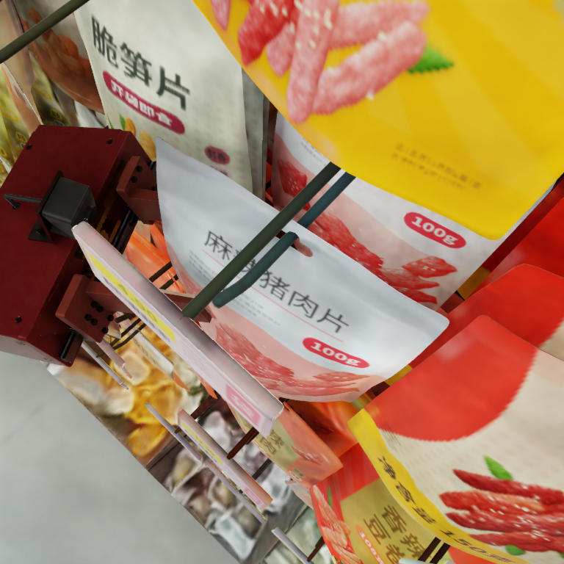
The estimated depth of the snack rack at (241, 260) from the camera is 22 cm.
The estimated depth of the spot at (176, 545) from the camera is 127 cm.
The estimated depth of the spot at (149, 208) from the camera is 35 cm.
The estimated depth of the spot at (131, 445) from the camera is 118 cm.
The estimated depth of the spot at (55, 164) from the camera is 36 cm.
